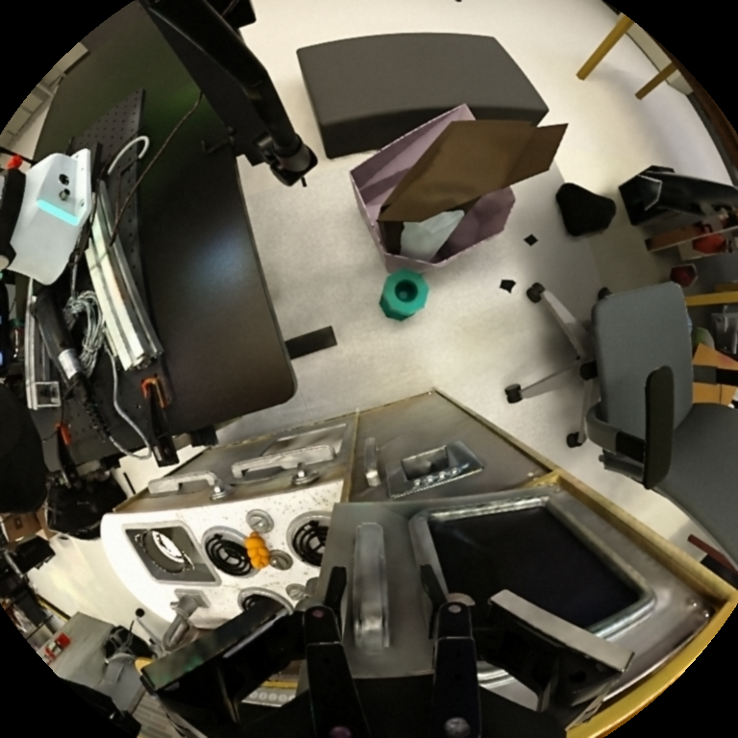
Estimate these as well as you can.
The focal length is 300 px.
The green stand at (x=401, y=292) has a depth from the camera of 87.2 cm.
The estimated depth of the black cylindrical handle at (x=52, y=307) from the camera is 25.6 cm.
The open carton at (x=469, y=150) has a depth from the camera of 44.9 cm.
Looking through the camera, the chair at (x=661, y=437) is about 36.7 cm away.
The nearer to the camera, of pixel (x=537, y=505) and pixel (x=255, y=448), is pixel (x=537, y=505).
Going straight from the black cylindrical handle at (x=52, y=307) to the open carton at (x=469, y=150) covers 75.5 cm.
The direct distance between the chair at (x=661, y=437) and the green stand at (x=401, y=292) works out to 76.9 cm.
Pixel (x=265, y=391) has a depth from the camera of 32.0 cm.
